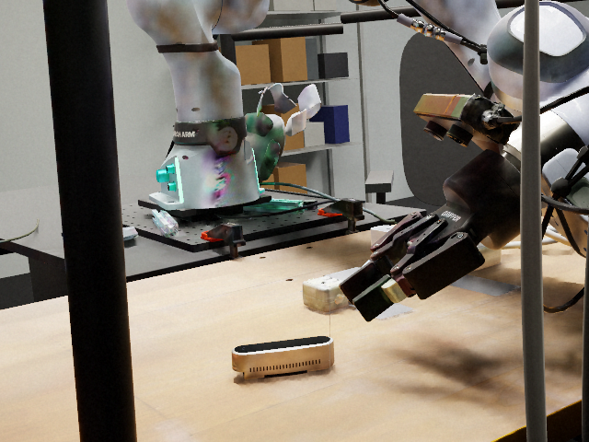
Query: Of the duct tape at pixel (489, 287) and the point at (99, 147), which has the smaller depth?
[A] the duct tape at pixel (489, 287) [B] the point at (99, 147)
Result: [B] the point at (99, 147)
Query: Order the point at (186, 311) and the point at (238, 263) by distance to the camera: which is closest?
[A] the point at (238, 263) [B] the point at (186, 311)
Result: [B] the point at (186, 311)
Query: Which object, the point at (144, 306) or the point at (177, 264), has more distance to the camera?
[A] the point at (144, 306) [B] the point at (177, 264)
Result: [B] the point at (177, 264)
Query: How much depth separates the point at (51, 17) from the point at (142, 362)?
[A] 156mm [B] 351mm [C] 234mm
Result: [B] 351mm
